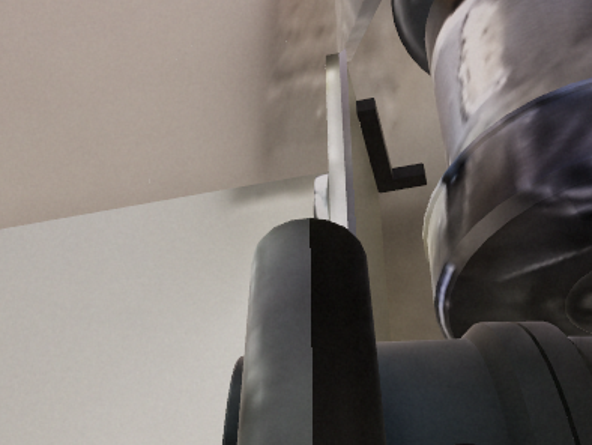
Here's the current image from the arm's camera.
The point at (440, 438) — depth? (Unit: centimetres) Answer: 13.7 centimetres.
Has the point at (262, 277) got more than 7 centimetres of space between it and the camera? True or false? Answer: True.
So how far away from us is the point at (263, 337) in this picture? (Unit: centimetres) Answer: 13.2 centimetres.
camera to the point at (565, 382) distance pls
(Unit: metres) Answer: 0.142 metres.
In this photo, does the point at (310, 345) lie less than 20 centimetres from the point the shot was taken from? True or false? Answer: True.
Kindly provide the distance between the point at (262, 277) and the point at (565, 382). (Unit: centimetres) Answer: 5.1 centimetres.
